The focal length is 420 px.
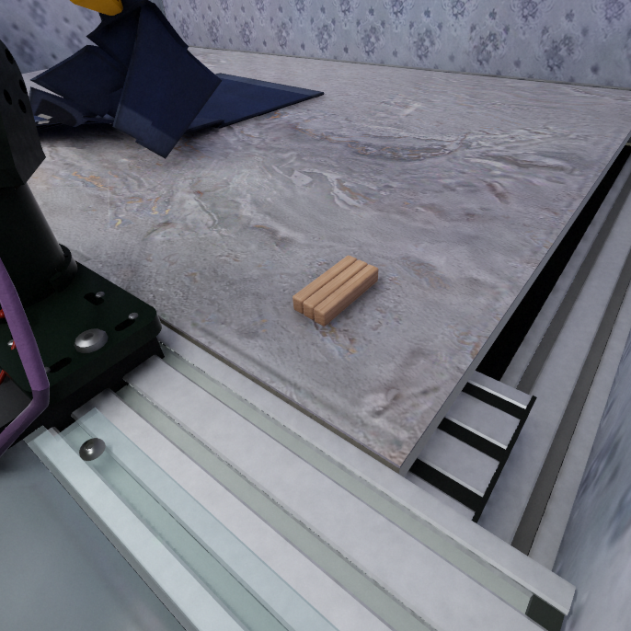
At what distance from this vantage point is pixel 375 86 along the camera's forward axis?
0.682 m

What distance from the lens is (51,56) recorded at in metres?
0.985

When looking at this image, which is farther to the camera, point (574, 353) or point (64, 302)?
point (574, 353)

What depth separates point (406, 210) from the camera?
0.355 m

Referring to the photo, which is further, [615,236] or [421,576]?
[615,236]

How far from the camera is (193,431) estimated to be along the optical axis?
20.0cm

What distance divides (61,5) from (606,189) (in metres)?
1.185

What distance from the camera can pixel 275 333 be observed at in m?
0.247

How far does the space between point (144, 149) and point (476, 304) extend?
0.436 meters

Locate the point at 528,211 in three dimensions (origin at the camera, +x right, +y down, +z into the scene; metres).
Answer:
(0.176, -0.086, 0.344)

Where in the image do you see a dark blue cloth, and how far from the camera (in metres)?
[138, 96], 0.411 metres

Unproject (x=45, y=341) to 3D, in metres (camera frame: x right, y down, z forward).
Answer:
(-0.136, 0.013, 0.212)

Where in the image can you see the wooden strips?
(327, 290)

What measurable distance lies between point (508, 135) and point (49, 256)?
0.477 meters

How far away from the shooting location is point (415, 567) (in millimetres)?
151

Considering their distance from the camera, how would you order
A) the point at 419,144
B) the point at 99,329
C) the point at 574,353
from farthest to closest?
the point at 419,144 → the point at 574,353 → the point at 99,329

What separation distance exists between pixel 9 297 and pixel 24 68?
110.7 cm

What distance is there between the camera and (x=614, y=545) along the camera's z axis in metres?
0.129

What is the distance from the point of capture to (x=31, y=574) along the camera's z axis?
0.499 ft
